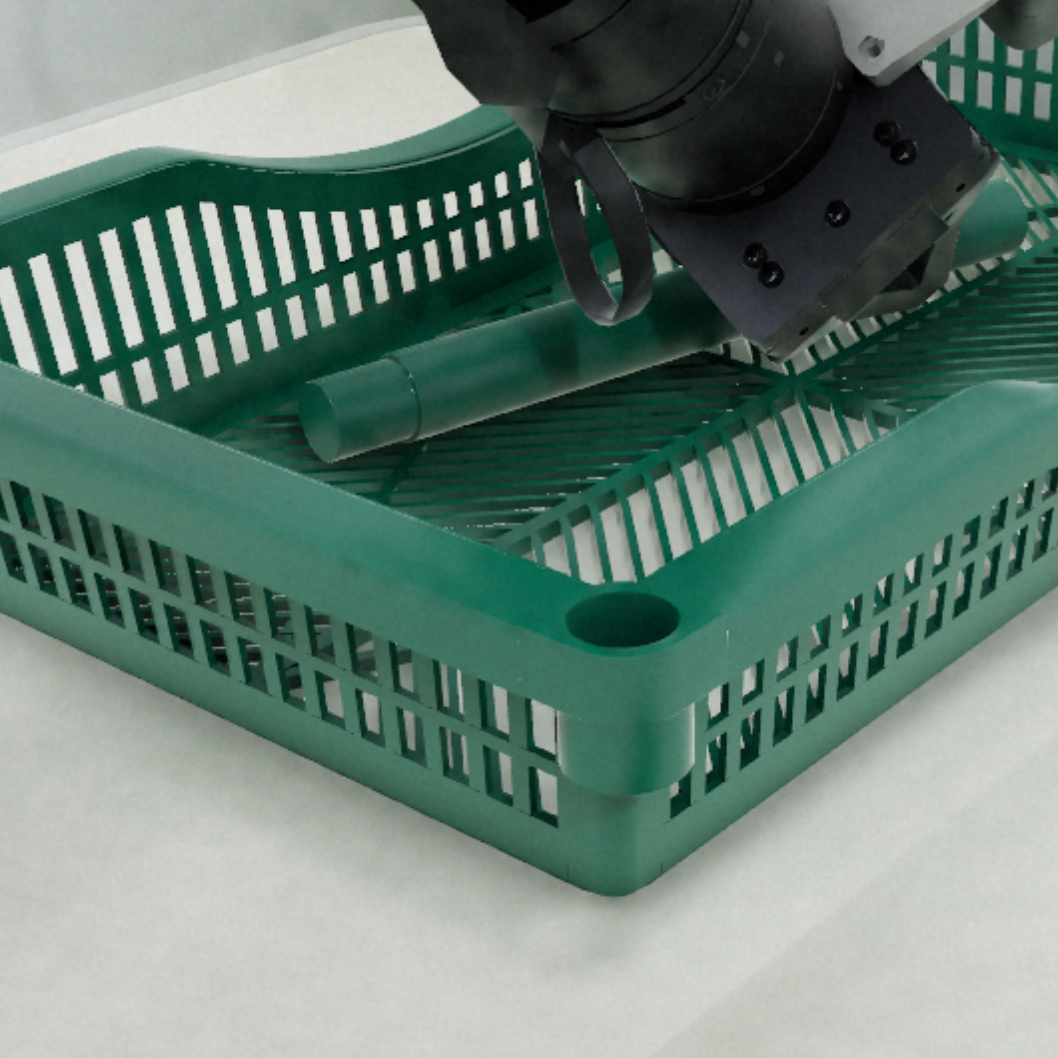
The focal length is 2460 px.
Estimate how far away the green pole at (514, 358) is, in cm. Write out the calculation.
Real size ~ 2.0 cm
Endpoints: (502, 319), (529, 405)
Size in pixels = sqrt((529 - 502)**2 + (405 - 319)**2) = 90 px
Distance = focal length * real size / size in pixels = 2460 * 2.0 / 90 = 54.7 cm
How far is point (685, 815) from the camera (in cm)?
40.6
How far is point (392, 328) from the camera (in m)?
0.613
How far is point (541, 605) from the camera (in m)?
0.362
